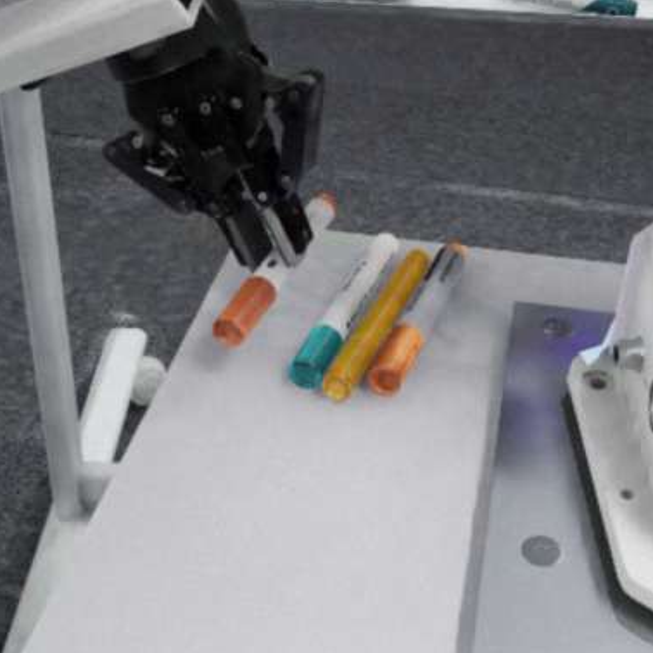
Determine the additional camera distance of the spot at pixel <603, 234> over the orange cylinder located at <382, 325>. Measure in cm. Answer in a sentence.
How much farther the spot at pixel <603, 234> is than the orange cylinder located at <382, 325> from the camera: 154.9 cm.
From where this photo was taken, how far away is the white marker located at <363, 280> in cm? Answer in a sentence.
The photo places the white marker located at <363, 280> at a depth of 67.8 cm.
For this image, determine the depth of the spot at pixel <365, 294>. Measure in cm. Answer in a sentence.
Measured from the camera, the spot at pixel <365, 294> is 67.3 cm away.
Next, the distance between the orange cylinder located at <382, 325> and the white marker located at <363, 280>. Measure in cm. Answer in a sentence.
The orange cylinder located at <382, 325> and the white marker located at <363, 280> sit about 4.1 cm from each other.
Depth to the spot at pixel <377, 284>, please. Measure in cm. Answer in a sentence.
From the viewpoint of this photo, the spot at pixel <377, 284> is 69.2 cm away.
